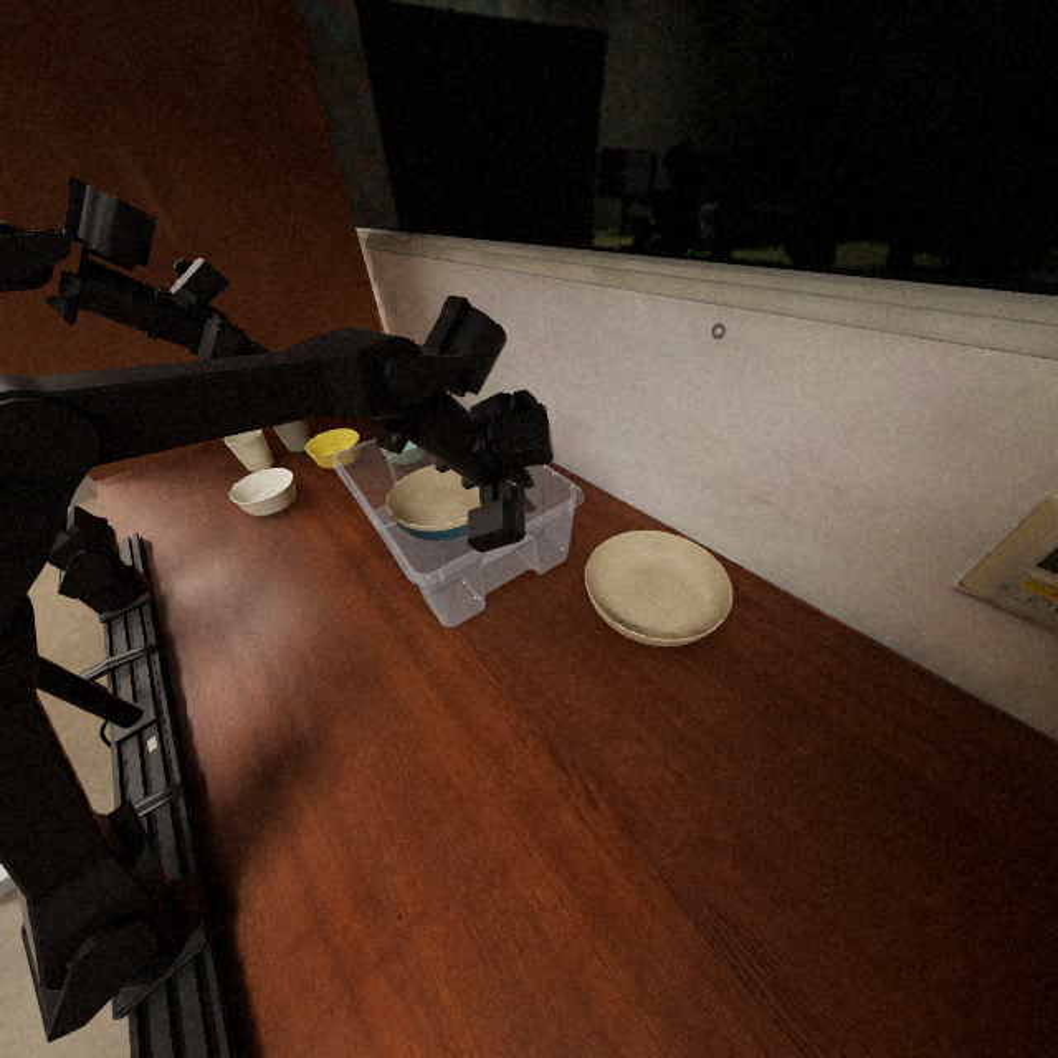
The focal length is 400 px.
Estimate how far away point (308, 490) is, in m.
0.87
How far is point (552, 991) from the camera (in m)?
0.32
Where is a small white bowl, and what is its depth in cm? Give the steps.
Pixel: (257, 496)
Opposite edges: (236, 502), (293, 483)
Apparent size = sqrt((293 - 236)^2 + (502 - 483)^2) = 60 px
Real size ≈ 12.6 cm
Distance = focal length * real size / apparent size = 400 * 12.6 / 60 = 84.0 cm
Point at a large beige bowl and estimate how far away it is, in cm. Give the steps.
Pixel: (648, 600)
Opposite edges: (587, 588), (732, 588)
Apparent size = 732 - 587 = 145 px
Real size ≈ 19.9 cm
Distance = focal length * real size / apparent size = 400 * 19.9 / 145 = 54.9 cm
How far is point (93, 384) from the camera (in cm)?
18.3
